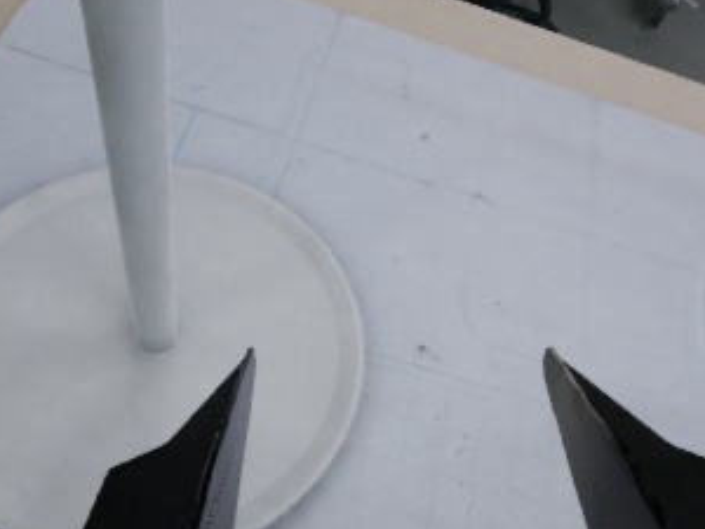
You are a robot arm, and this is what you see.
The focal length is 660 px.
How distant is the spot at (203, 78) from the spot at (48, 158)?
A: 53 mm
B: 159 mm
C: 76 mm
D: 110 mm
D
How much distance separates the camera from the spot at (203, 78)?
A: 218 mm
B: 429 mm
C: 841 mm
D: 1650 mm
B
Along the viewing direction, how far away is the spot at (48, 158)?
A: 674 mm
B: 2198 mm
C: 1217 mm
D: 374 mm
D
How far is the spot at (200, 78) from where the picture was taken?
A: 252 mm
B: 428 mm
B
quick check: the spot at (243, 285) or the spot at (10, 67) closer to cam?
A: the spot at (243, 285)
B: the spot at (10, 67)
A
